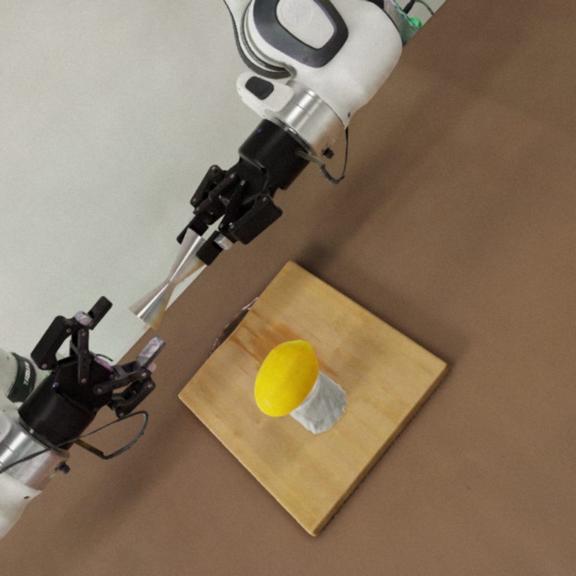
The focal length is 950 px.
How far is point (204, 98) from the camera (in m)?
1.974
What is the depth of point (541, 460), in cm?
94.0
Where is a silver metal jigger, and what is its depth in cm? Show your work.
Position in the image: (190, 264)
Edges: (141, 320), (203, 238)
Apparent size = √((203 - 141)² + (320 - 238)²) = 103 px
Real size ≈ 11.6 cm
Distance = focal length · real size / apparent size = 950 · 11.6 / 103 = 107.0 cm
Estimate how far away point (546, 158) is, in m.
1.148
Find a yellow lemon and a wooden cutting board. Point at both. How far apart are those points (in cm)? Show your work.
Yellow lemon: pixel (290, 374), depth ≈ 103.7 cm
Wooden cutting board: pixel (297, 480), depth ≈ 109.0 cm
Offset across the image ≈ 12.6 cm
Depth offset = 109.0 - 103.7 = 5.3 cm
Straight-line distance = √(offset across the image² + depth offset²) = √(12.6² + 5.3²) = 13.7 cm
